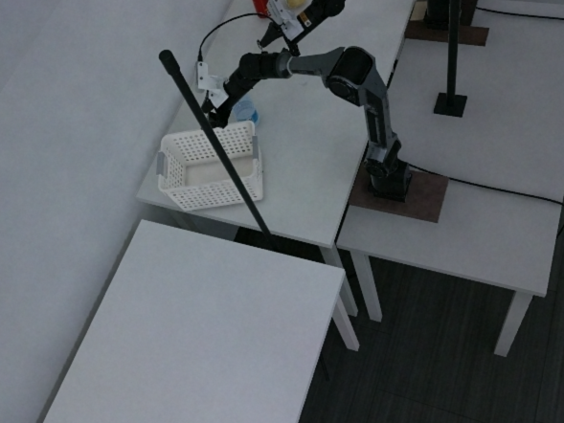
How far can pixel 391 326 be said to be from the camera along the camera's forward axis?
209.4cm

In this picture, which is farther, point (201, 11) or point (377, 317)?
point (377, 317)

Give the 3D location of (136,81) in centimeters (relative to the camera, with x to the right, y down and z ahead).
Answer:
(-39.7, -35.4, 158.9)

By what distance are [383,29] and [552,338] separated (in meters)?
1.16

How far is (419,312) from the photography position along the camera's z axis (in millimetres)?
2095

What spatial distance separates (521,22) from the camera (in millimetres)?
1724

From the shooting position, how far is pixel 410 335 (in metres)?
2.06

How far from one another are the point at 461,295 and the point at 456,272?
721 millimetres

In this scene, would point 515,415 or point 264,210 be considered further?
point 515,415

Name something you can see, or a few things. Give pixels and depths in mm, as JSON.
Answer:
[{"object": "white basket", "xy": [206, 180], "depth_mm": 1660}]

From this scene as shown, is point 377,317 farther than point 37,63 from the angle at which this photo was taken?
Yes

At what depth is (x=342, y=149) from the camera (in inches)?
63.31

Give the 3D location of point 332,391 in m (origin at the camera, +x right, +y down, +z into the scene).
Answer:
(0.176, 0.627, 2.034)

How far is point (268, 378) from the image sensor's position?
1358 millimetres

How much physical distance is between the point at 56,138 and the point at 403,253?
88.4 cm

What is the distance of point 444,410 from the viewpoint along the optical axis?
6.325ft

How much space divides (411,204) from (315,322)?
1.301ft

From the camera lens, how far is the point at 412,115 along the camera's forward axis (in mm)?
1658
